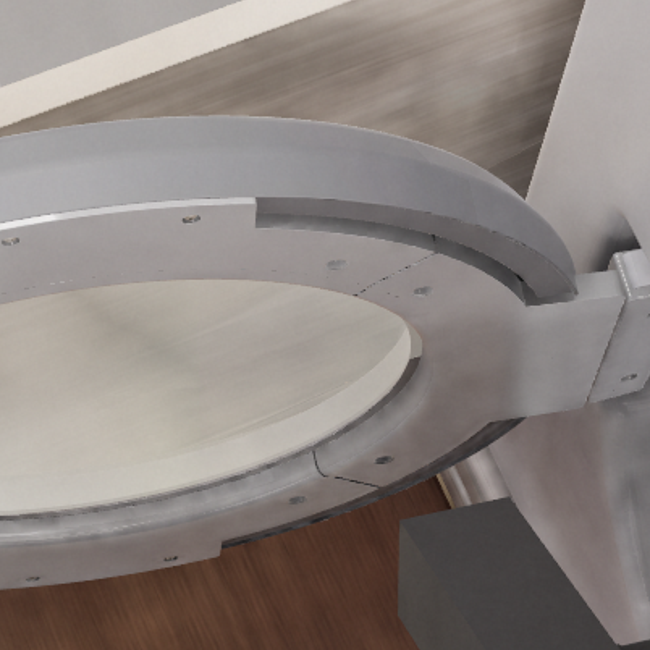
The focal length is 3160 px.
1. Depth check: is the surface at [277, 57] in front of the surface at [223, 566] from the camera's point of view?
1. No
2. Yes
2
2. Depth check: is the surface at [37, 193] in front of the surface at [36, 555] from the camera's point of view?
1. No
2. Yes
2
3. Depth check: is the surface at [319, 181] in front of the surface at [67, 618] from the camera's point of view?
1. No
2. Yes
2
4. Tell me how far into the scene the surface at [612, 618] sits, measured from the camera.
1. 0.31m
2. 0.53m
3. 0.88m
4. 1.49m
3
